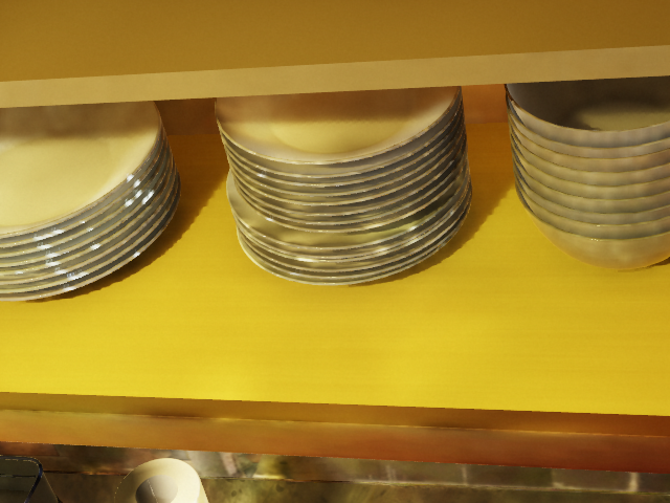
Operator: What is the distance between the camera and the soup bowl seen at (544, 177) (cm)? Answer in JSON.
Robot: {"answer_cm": 81.7}
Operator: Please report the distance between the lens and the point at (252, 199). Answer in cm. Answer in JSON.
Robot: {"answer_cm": 89.0}
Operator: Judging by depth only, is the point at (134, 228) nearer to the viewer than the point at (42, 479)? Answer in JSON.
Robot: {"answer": true}
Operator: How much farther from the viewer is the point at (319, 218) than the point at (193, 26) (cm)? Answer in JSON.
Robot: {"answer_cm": 13.7}
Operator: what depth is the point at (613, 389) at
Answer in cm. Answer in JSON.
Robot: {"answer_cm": 78.9}
